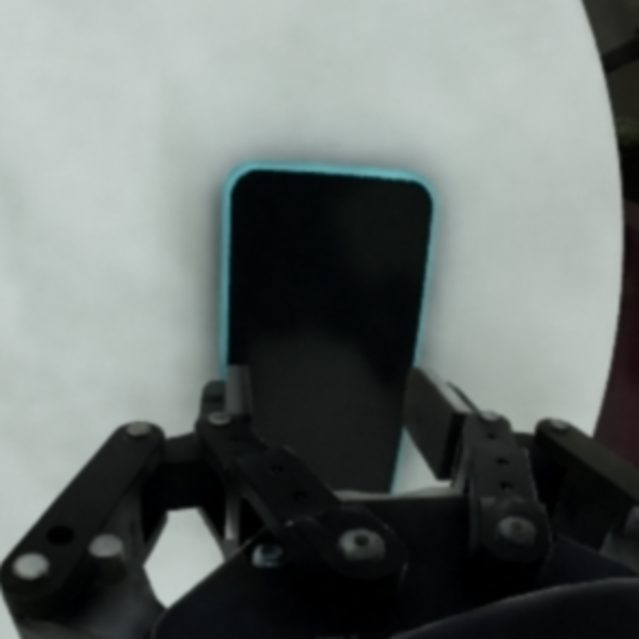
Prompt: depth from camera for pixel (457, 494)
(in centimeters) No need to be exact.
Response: It's roughly 10 centimeters from the lens.

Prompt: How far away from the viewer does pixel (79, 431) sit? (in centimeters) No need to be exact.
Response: Approximately 19 centimeters.

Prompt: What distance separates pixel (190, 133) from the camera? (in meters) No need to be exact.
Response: Maybe 0.16 meters.

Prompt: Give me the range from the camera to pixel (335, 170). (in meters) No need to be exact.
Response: Depth: 0.17 meters.

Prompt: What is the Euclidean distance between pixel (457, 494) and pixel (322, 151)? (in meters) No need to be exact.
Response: About 0.12 meters, straight-line.

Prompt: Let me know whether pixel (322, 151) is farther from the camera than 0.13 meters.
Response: yes

